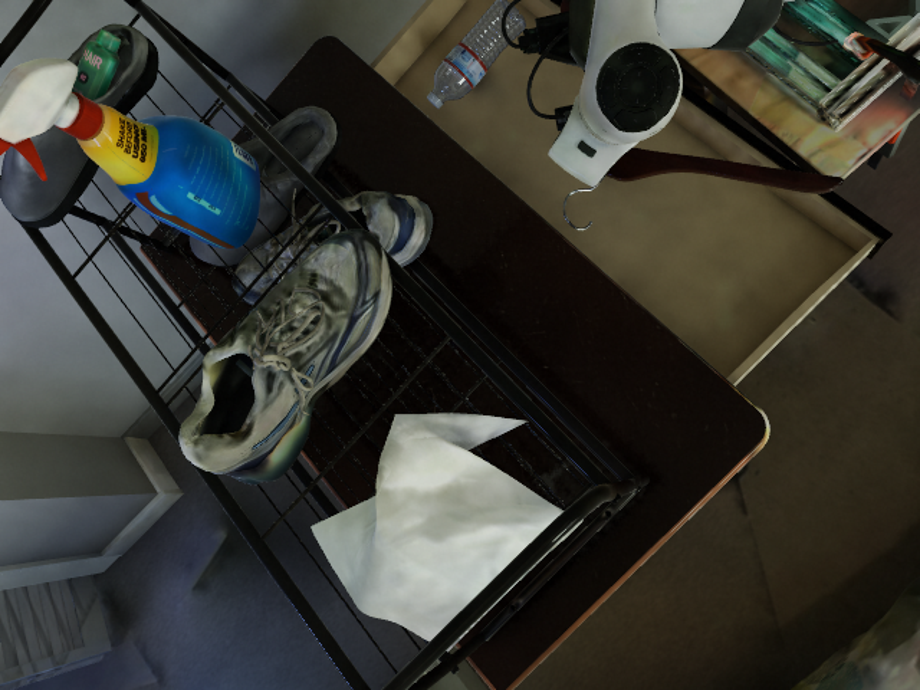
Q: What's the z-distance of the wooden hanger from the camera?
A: 82.2 centimeters
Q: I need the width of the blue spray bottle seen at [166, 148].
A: 10.1 centimeters
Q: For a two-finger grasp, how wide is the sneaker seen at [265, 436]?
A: 10.7 centimeters
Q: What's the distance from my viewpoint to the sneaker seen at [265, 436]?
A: 64.2 centimeters
